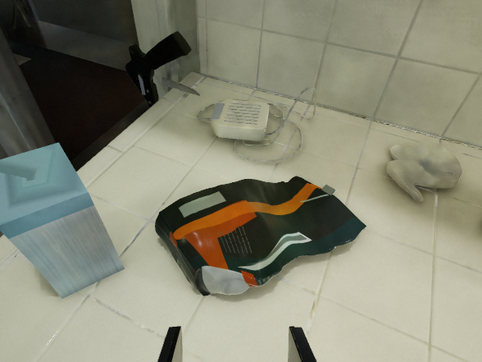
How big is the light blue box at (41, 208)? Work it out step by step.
Real size ≈ 15.2 cm
Edge pixels: (16, 155), (81, 289)
Size in the image = √((81 - 16)² + (289 - 155)²) = 149 px
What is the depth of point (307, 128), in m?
0.548
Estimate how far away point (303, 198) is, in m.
0.427
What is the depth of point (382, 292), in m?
0.350
